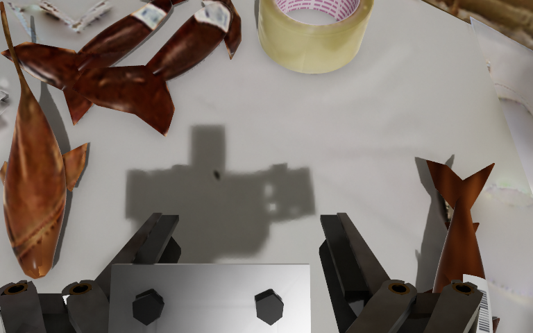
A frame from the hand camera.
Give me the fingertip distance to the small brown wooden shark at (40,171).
0.178 m
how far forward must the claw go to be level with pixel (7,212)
0.079 m
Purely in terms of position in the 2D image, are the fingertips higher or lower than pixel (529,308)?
higher
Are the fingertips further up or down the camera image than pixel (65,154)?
down
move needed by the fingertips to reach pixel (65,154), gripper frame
left 0.149 m, up 0.002 m, forward 0.132 m
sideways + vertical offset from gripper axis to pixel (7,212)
left 0.167 m, down 0.025 m
